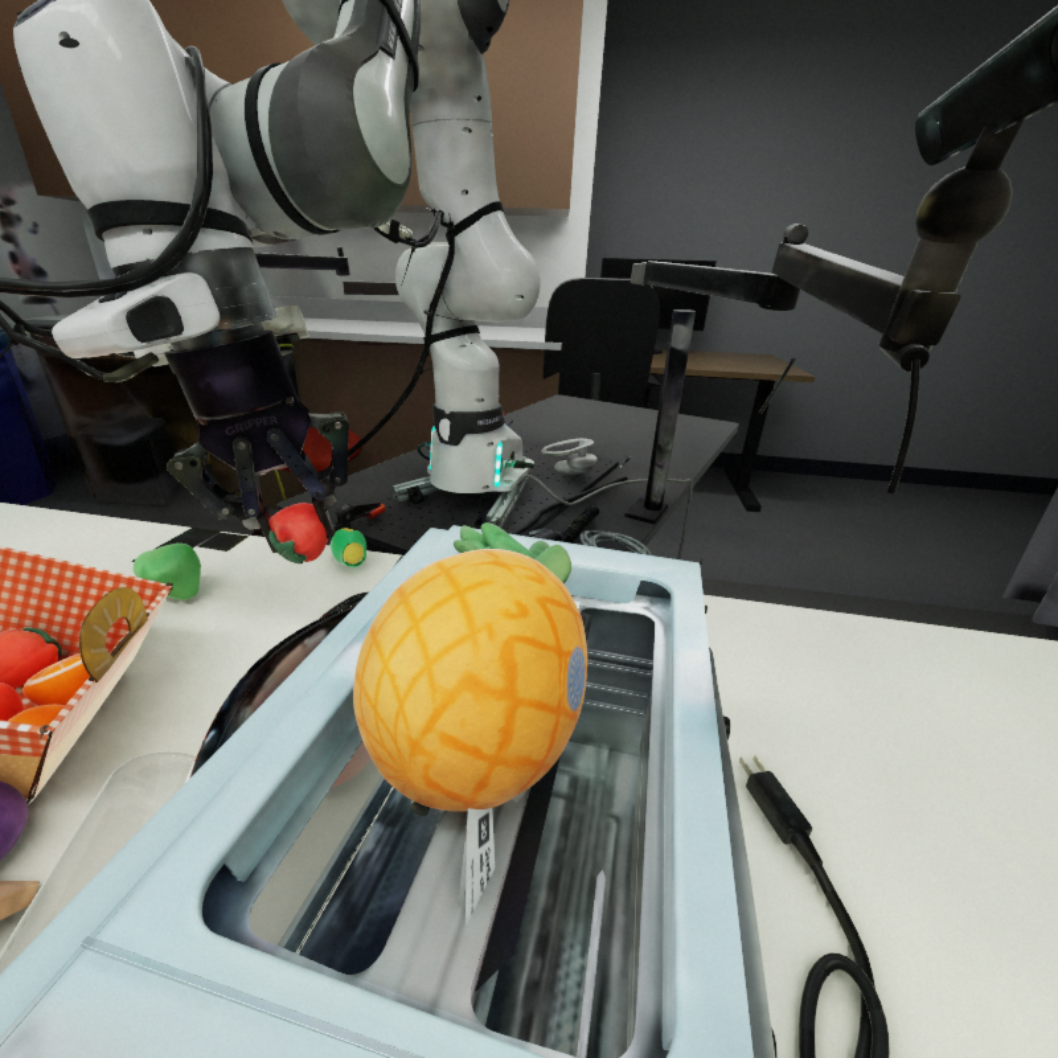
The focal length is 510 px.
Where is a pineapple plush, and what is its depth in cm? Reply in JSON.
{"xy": [459, 653], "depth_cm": 14.9}
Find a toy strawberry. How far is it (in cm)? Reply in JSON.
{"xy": [291, 541], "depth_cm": 42.6}
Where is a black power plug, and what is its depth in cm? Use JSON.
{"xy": [798, 829], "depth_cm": 35.8}
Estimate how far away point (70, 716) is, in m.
0.350
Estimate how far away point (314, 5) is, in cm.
42.4
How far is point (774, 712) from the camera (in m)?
0.478
